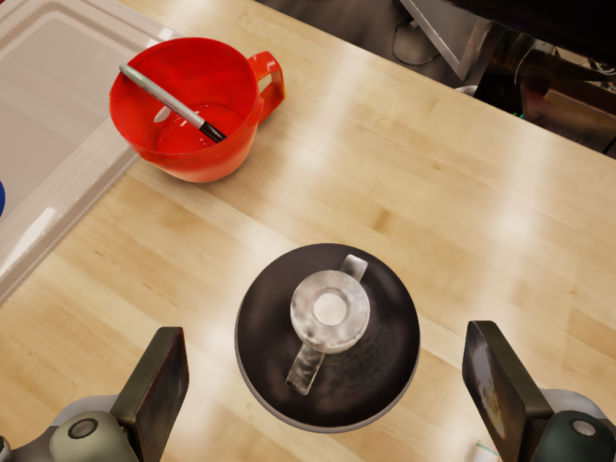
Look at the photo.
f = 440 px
Work out how far the spot at pixel (194, 19) is from the gray marker at (159, 93).
A. 405 millimeters
B. 187 millimeters
Answer: B
Please compute the straight-line distance between the spot at pixel (178, 341) and the spot at pixel (359, 246).
A. 312 millimeters
B. 757 millimeters
C. 486 millimeters
Answer: A
From where this photo was taken, how far away is the gray marker at (159, 93)?
A. 417 millimeters
B. 54 millimeters
C. 211 millimeters
D. 107 millimeters
Answer: A
Which is the closer of the two, the spot at pixel (194, 19) or the spot at pixel (161, 273)?
A. the spot at pixel (194, 19)
B. the spot at pixel (161, 273)
Answer: B
I want to know how far the spot at pixel (516, 222) is from the camera.
A. 430 millimeters
B. 666 millimeters
Answer: A
the camera and the spot at pixel (517, 272) less than 700 millimeters apart?
A. No
B. Yes
Answer: B
Would you say the spot at pixel (371, 125) is behind the spot at pixel (178, 341), depth-wise, from the camera's view?
A. Yes
B. No
Answer: A
Give me the depth of the spot at pixel (359, 246).
A. 424 millimeters
B. 2425 millimeters
C. 1355 millimeters
D. 758 millimeters
Answer: A
